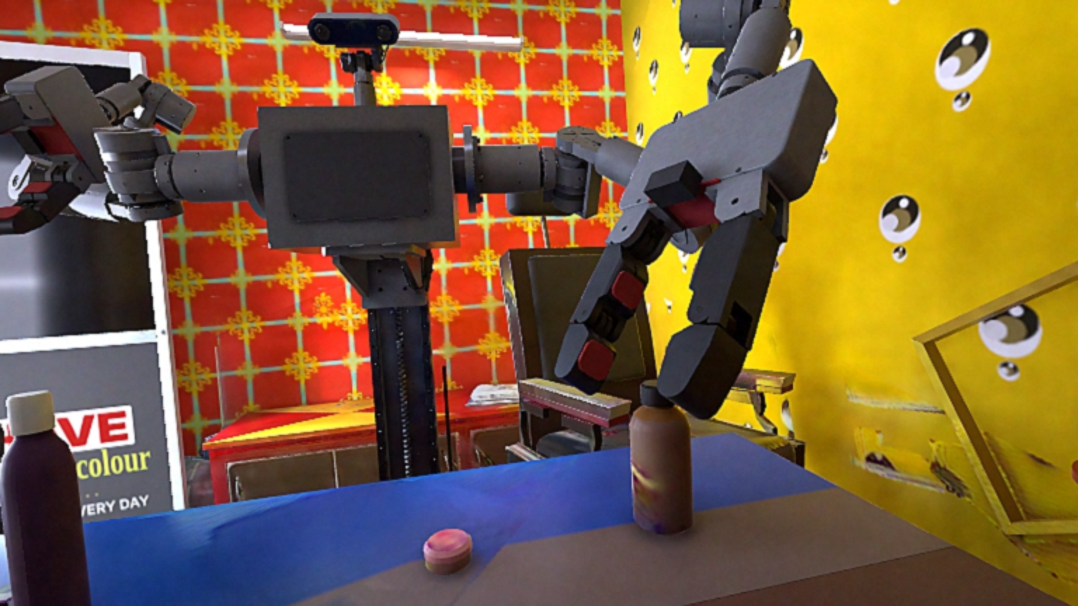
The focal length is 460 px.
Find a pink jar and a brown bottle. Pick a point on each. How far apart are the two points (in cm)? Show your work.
Pink jar: at (456, 549), depth ≈ 33.5 cm
Brown bottle: at (659, 483), depth ≈ 36.3 cm
Difference in the image plane ≈ 16.1 cm
Depth difference = 36.3 − 33.5 = 2.8 cm
Distance = √(difference in the image plane² + depth difference²) = √(16.1² + 2.8²) = 16.3 cm
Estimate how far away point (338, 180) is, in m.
0.79
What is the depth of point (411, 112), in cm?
80.0
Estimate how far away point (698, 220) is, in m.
0.42
